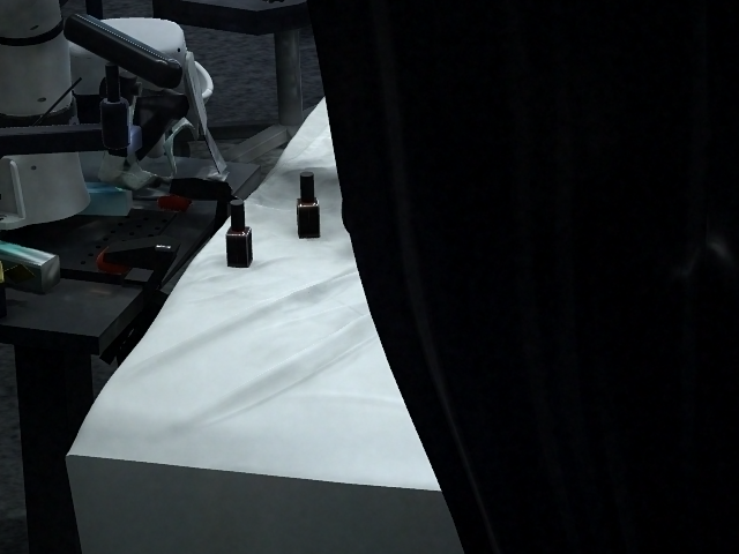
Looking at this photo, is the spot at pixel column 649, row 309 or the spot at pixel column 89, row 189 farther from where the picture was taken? spot at pixel column 89, row 189
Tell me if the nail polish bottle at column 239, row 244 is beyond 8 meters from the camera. no
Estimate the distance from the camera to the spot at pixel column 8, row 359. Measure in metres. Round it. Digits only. 4.8
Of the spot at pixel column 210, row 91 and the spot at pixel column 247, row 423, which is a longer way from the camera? spot at pixel column 210, row 91
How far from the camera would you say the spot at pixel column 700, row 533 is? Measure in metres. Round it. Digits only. 2.3
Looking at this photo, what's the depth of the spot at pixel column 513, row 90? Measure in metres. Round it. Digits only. 2.2
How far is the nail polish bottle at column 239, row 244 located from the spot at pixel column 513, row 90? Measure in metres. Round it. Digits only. 1.0
